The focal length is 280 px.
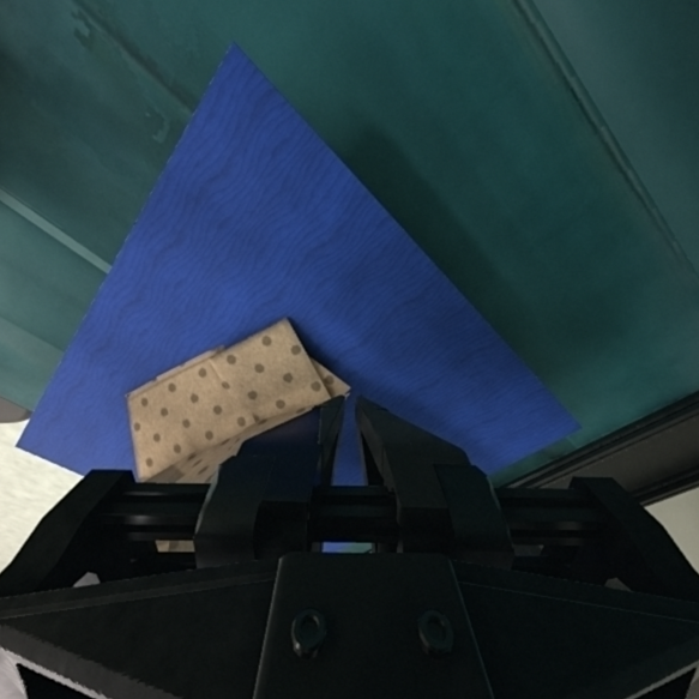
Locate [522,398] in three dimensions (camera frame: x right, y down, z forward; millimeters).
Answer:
(168, 46, 284)

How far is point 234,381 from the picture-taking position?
0.248 meters

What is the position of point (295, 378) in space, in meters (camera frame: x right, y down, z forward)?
(-0.047, 0.023, 0.245)

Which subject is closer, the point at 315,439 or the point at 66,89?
the point at 315,439

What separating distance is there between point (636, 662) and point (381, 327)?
20.7 cm

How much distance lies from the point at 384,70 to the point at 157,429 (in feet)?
1.216

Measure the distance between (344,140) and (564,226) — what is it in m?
0.231

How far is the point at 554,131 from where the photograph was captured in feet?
0.788

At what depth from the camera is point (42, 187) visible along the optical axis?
26.4 centimetres

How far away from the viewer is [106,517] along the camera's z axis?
2.88 inches

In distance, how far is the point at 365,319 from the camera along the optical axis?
238mm

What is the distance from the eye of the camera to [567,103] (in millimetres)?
230

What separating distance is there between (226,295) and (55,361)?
33.6 centimetres

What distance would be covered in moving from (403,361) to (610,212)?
0.827ft

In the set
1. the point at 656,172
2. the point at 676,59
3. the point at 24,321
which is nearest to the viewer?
the point at 676,59

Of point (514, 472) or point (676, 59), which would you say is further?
point (514, 472)

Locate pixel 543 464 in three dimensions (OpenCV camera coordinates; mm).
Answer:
(315, 184, 481)

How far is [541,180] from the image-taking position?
260mm

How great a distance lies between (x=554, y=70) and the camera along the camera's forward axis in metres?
0.218

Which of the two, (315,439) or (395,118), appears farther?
(395,118)

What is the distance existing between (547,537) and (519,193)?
0.295m

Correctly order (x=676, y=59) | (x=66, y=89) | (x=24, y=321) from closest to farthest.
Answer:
(x=676, y=59)
(x=66, y=89)
(x=24, y=321)

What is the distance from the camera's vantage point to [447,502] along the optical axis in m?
0.070
